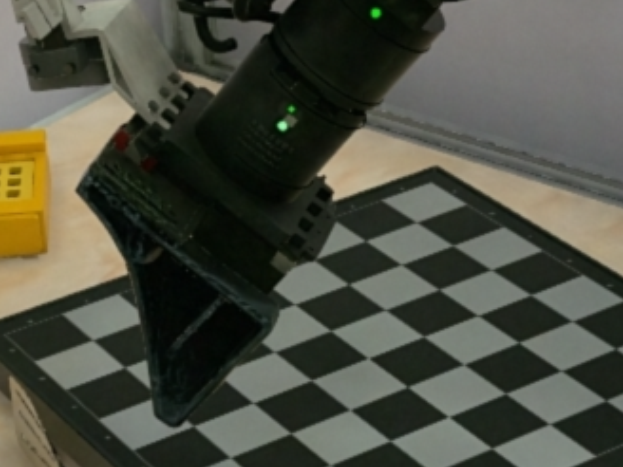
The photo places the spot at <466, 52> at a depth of 5.2 ft.
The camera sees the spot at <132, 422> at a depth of 4.1 ft.
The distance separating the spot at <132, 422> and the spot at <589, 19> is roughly 1.4 ft.
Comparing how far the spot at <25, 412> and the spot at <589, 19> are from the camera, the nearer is the spot at <25, 412>.
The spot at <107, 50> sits 3.4 ft from the camera.
